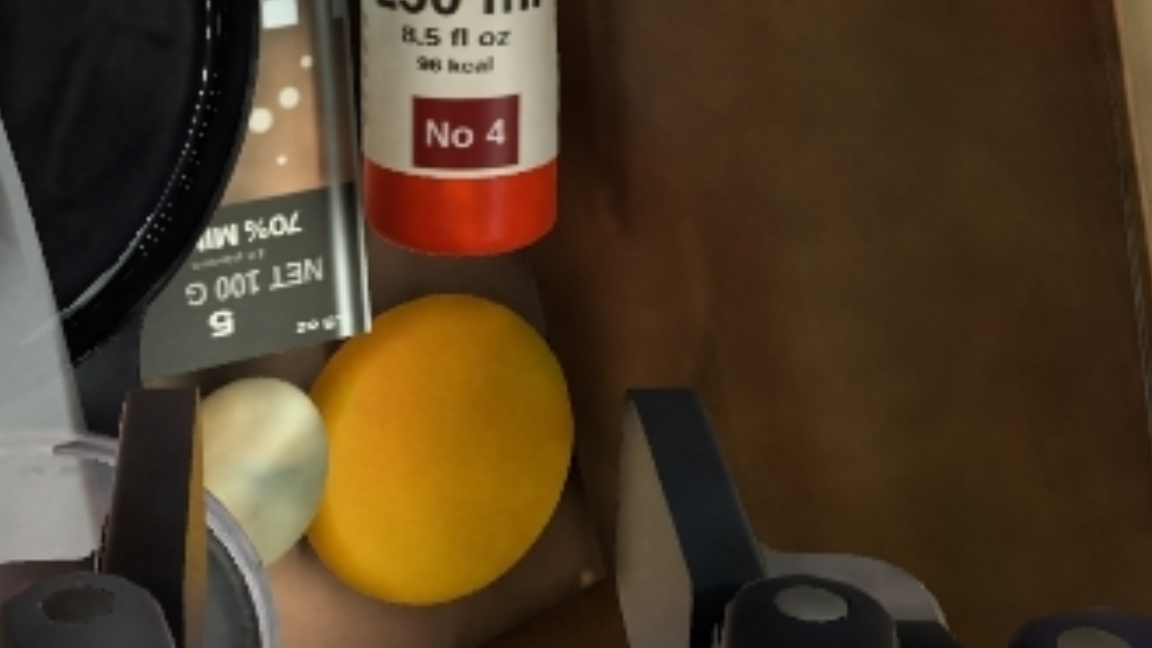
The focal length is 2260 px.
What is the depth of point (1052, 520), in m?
0.322
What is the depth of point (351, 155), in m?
0.385
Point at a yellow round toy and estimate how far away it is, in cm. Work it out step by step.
Pixel: (404, 429)
Opposite edges: (436, 602), (444, 294)
Size in pixels = √((444 − 436)² + (602 − 294)²) = 308 px
Real size ≈ 5.9 cm
Depth = focal length × real size / size in pixels = 2260 × 5.9 / 308 = 43.3 cm
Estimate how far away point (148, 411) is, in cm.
19.4
